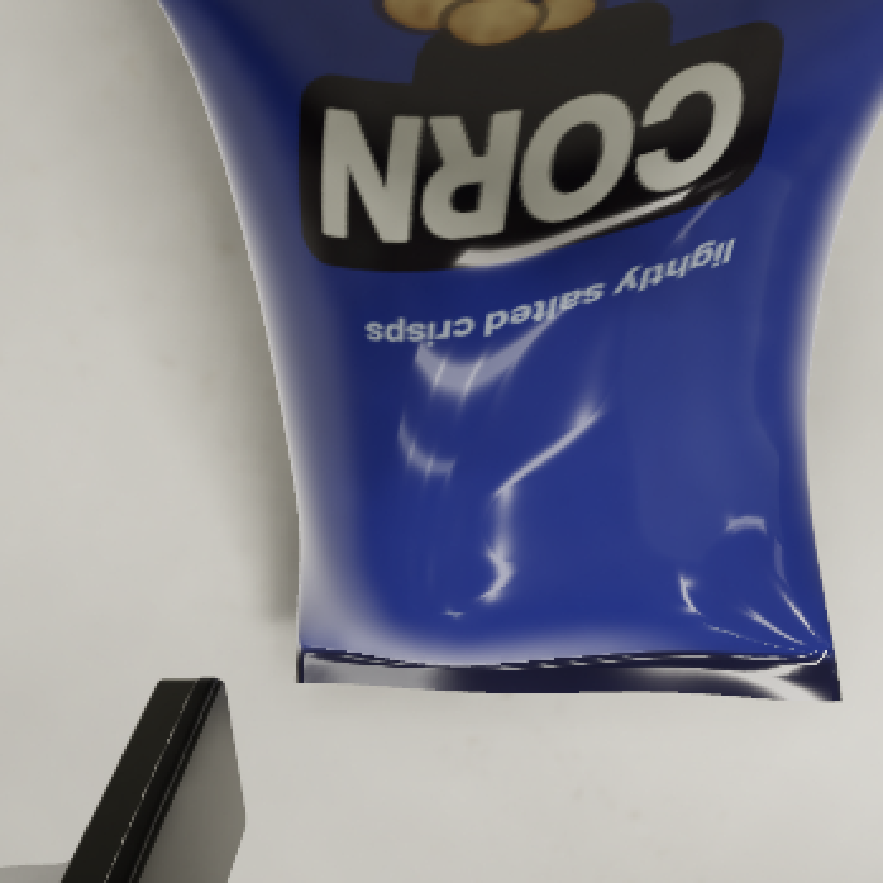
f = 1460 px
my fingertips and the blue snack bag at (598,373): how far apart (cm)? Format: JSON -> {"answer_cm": 5.3}
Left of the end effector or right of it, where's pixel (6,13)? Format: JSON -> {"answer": "left"}
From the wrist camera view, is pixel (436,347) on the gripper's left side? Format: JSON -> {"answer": true}
